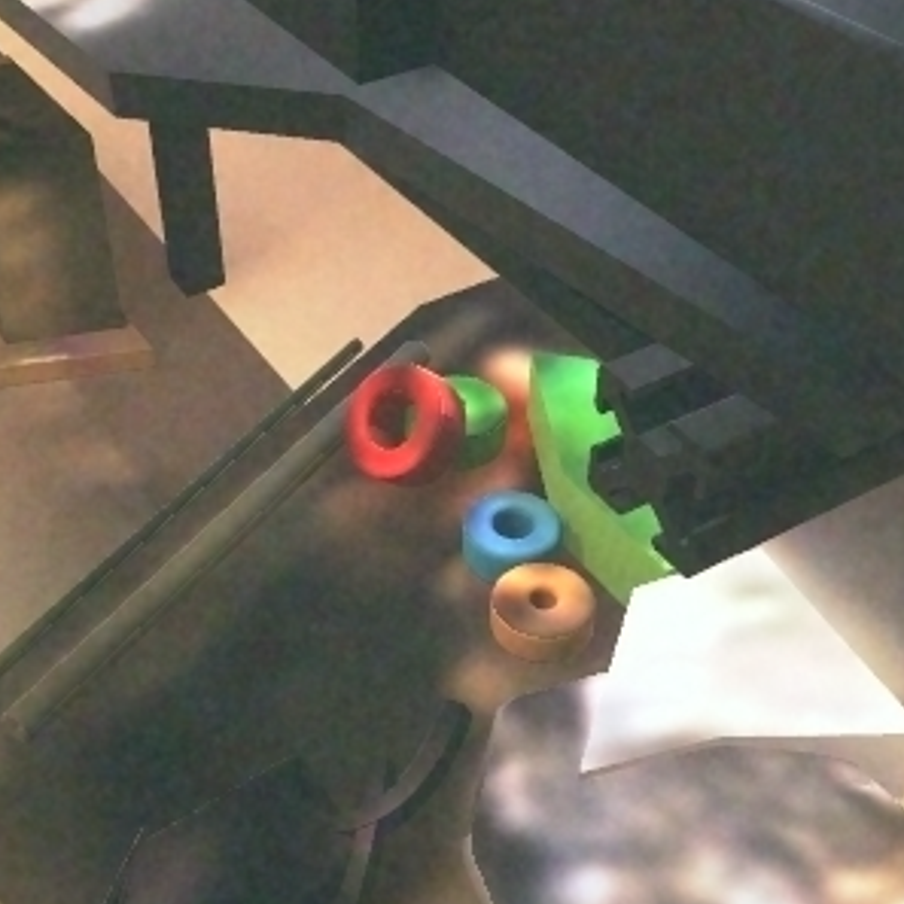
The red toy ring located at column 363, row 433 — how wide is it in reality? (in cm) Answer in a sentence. The width across the red toy ring located at column 363, row 433 works out to 3.8 centimeters.
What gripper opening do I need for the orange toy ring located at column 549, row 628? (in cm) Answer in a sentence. The orange toy ring located at column 549, row 628 measures 2.7 centimeters across.
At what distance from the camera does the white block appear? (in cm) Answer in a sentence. Relative to the camera, the white block sits at a depth of 33.4 centimeters.
